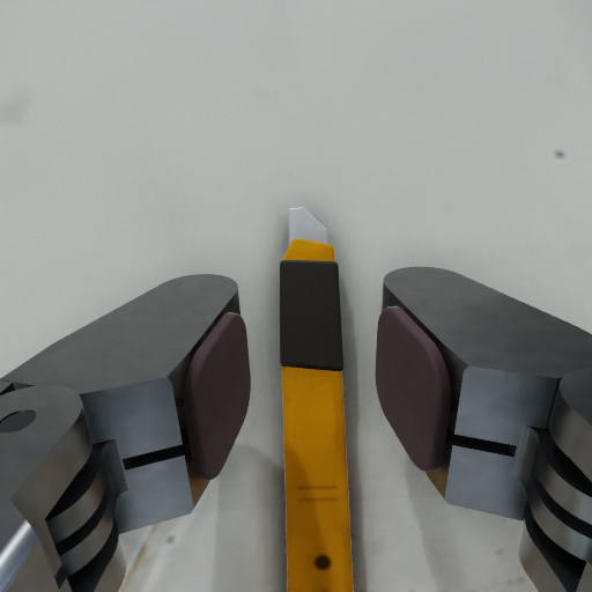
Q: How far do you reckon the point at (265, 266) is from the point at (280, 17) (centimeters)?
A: 10.6 cm
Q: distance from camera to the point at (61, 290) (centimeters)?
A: 15.3 cm
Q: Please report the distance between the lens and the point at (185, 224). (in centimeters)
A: 15.9 cm
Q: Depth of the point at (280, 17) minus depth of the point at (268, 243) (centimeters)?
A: 2.6 cm
